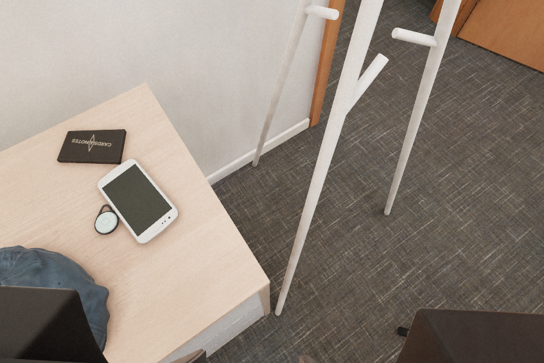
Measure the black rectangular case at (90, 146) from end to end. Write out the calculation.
Real size: about 10.0 cm
Endpoints: (61, 146), (123, 146)
Size in pixels = 123 - 61 = 62 px
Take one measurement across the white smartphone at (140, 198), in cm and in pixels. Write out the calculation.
Real size: about 6.7 cm
Endpoints: (118, 215), (157, 186)
Size in pixels = sqrt((157 - 118)^2 + (215 - 186)^2) = 49 px
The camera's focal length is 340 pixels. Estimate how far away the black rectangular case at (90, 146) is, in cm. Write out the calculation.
Distance = focal length * real size / size in pixels = 340 * 10.0 / 62 = 54.8 cm
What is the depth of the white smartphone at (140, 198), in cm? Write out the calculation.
Distance = focal length * real size / size in pixels = 340 * 6.7 / 49 = 46.5 cm
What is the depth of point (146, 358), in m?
0.40
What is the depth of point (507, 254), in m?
1.08
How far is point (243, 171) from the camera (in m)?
1.25
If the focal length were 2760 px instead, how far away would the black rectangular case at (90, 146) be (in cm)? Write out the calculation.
Distance = focal length * real size / size in pixels = 2760 * 10.0 / 62 = 445.2 cm
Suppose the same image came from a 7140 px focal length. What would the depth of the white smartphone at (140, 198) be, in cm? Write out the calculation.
Distance = focal length * real size / size in pixels = 7140 * 6.7 / 49 = 976.3 cm
